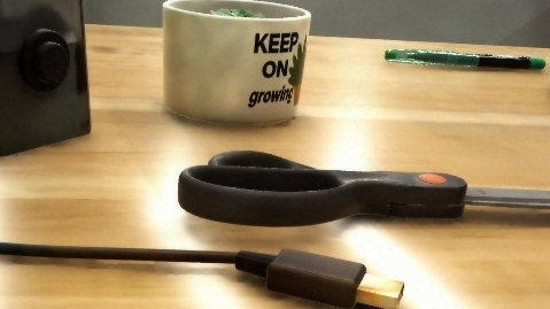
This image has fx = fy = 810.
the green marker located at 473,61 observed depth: 634 mm
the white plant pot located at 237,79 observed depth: 412 mm
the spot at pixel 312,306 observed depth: 242 mm
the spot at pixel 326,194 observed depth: 288 mm
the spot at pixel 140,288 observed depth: 243 mm
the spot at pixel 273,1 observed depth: 1820 mm
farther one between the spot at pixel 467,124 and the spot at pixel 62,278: the spot at pixel 467,124
